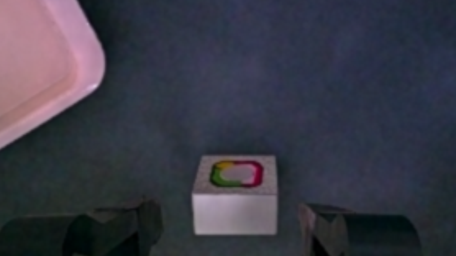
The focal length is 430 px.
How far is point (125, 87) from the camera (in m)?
0.21
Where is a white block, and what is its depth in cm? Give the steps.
Location: (240, 179)
Opposite edges: (191, 195), (276, 195)
Span in the image = 276 - 191 = 85 px
Physical span ≈ 3.6 cm
Depth = focal length × physical span / span in the image = 430 × 3.6 / 85 = 18.2 cm
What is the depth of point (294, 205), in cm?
23.3
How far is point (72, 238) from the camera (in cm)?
12.1
